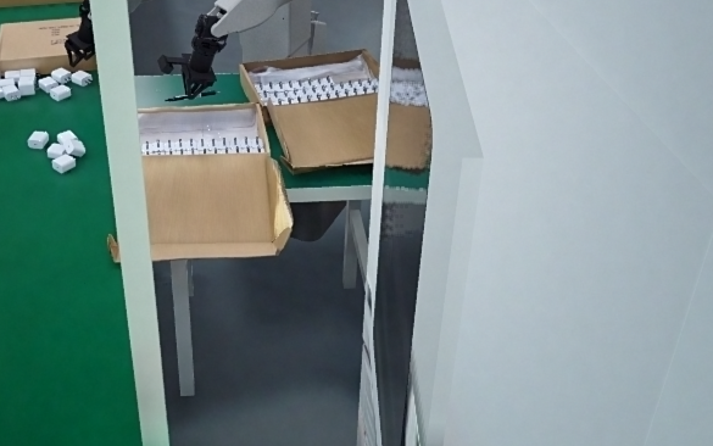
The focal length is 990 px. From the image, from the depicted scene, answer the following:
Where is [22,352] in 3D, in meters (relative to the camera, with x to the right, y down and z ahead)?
(-0.685, 0.266, 2.005)

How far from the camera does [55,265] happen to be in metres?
2.233

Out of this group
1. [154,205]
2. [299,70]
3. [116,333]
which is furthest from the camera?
[299,70]

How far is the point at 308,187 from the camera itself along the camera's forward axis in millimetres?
2413

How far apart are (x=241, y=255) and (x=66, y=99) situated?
90.9cm

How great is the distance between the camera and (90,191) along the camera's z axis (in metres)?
2.469

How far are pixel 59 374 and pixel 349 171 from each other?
88.6cm

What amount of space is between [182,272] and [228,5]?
701 mm

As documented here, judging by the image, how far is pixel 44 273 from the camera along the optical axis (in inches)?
86.91

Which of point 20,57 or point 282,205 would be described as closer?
point 282,205

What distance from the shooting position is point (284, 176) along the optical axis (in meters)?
2.446

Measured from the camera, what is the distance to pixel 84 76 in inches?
113.75

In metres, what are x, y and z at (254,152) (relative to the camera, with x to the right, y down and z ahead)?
(-0.250, -0.171, 2.409)

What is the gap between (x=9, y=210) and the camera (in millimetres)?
2391

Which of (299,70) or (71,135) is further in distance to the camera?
(299,70)

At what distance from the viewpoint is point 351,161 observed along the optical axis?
2.493 meters

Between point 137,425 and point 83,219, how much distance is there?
68.5 centimetres
